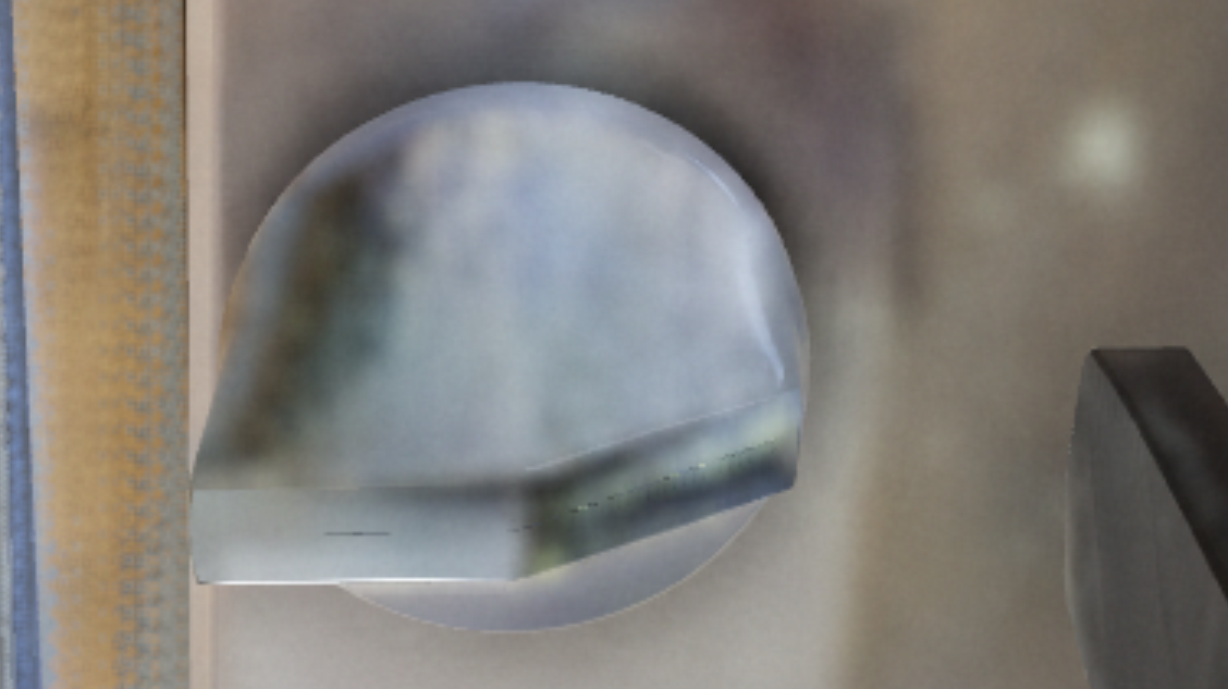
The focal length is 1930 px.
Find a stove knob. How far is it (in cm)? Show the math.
Pixel: (442, 288)
Endpoints: (225, 306), (805, 409)
Size in the image = sqrt((805 - 225)^2 + (409 - 306)^2) = 589 px
Actual size ≈ 4.5 cm
Distance from the camera = focal length * actual size / size in the image = 1930 * 4.5 / 589 = 14.7 cm
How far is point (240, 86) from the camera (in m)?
0.15
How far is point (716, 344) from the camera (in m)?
0.14
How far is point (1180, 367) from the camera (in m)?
0.13
